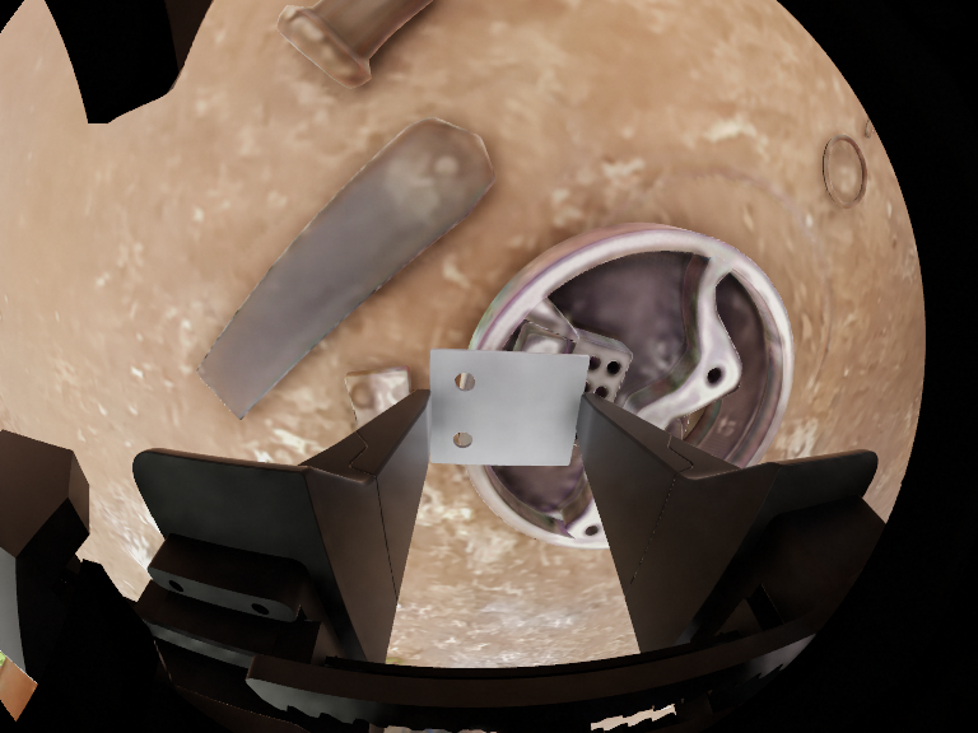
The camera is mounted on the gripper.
**Would you say the thin ring at pixel <864, 190> is left or right of the gripper?**
right

**Is the tool tip left of the flat grey metal bar at pixel <269, 341>? True or false?**
False

**In the approach direction, what's the distance between the fingertips and the thin ring at pixel <864, 190>? Answer in centimetres.**
4.5

**How much distance separates the camera from the flat grey metal bar at pixel <269, 341>? Answer in centimetres.**
14.8

